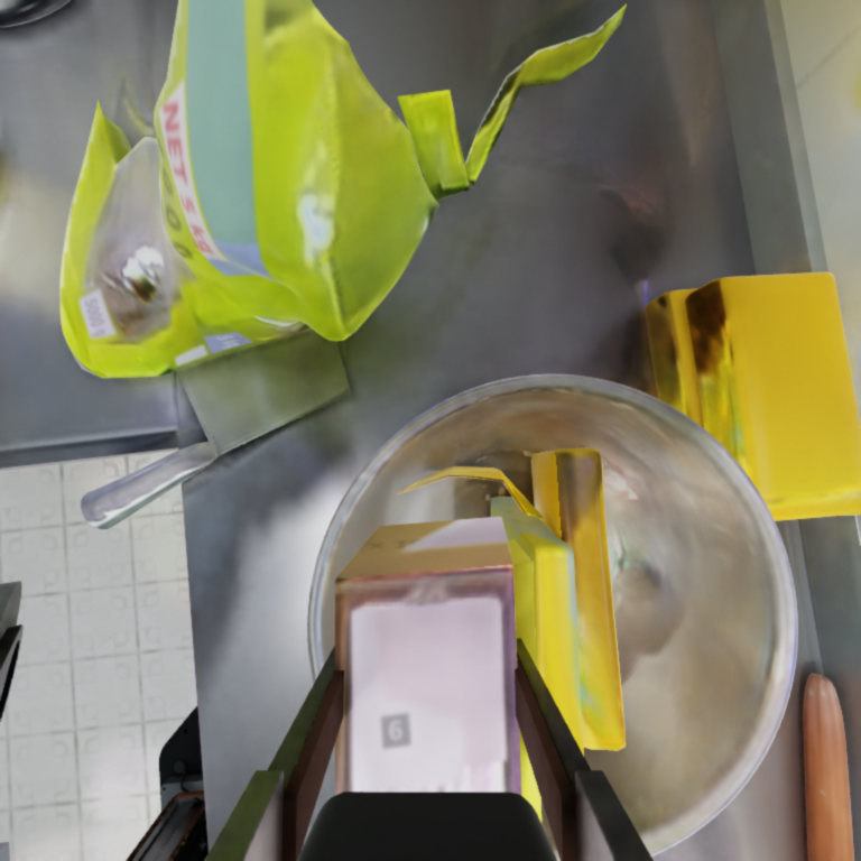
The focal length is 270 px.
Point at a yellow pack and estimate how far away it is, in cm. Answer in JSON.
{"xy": [563, 479], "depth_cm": 18.1}
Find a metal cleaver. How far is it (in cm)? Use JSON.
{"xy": [225, 385], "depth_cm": 27.1}
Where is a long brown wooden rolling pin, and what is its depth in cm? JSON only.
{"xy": [824, 840], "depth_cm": 23.8}
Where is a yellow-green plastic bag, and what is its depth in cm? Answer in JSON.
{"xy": [297, 155], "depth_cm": 11.6}
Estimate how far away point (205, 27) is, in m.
0.115
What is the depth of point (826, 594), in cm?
25.1
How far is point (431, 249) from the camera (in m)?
0.280
